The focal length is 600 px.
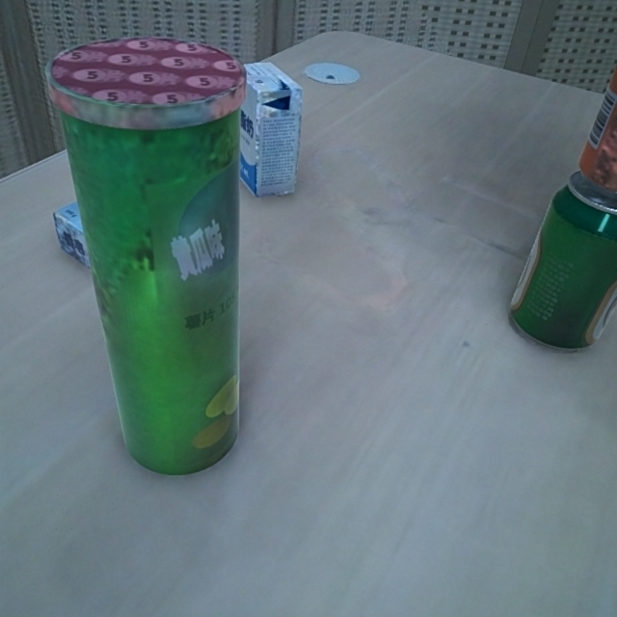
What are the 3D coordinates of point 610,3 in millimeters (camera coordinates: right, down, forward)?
(558, -563, 1105)

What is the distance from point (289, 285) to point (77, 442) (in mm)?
193

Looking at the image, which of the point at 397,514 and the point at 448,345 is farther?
the point at 448,345

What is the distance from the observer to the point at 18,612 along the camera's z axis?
0.269 m

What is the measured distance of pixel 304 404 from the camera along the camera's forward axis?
37.4cm

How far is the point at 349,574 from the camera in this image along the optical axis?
0.965 feet

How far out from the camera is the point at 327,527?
312 mm

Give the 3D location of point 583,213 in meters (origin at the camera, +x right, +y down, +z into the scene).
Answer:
(0.169, -0.058, 0.367)

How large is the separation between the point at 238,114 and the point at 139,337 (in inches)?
4.12

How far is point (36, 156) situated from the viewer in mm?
1362

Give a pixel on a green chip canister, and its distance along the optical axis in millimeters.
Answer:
(177, 401), 289 millimeters

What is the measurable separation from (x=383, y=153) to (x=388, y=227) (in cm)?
14.6

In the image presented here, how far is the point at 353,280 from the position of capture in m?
0.474

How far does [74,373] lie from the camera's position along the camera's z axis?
1.240ft

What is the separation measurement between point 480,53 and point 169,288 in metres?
1.082

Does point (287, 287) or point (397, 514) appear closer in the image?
point (397, 514)

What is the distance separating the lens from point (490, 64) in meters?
1.149

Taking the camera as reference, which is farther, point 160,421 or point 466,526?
point 466,526
